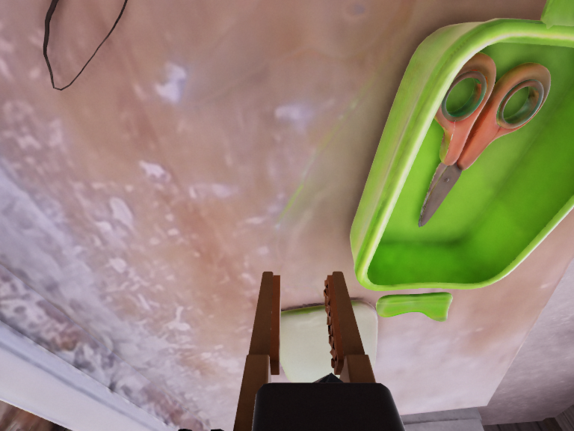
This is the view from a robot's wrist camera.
[request] need distance the spot at (x=229, y=164) to the spot at (x=159, y=293)
I need it in cm.
[reply] 16.1 cm
[request] How far away does the spot at (x=159, y=293) sit from the point where this was shot (cm)?
[reply] 28.6 cm
[request] Does the camera see the spot at (x=488, y=163) at a greater distance than the orange scissors @ (x=488, y=106)? True or false?
[reply] true
[request] Compute the norm of the vector from the spot at (x=303, y=160) to the orange scissors @ (x=488, y=106). I need it in cm.
[reply] 11.0 cm
[request] How far into the scene is the spot at (x=498, y=91), counting from the camera (cm)?
[reply] 16.6 cm
[request] Which one's nearer, the spot at (x=303, y=160) or the spot at (x=453, y=66)?
[reply] the spot at (x=453, y=66)
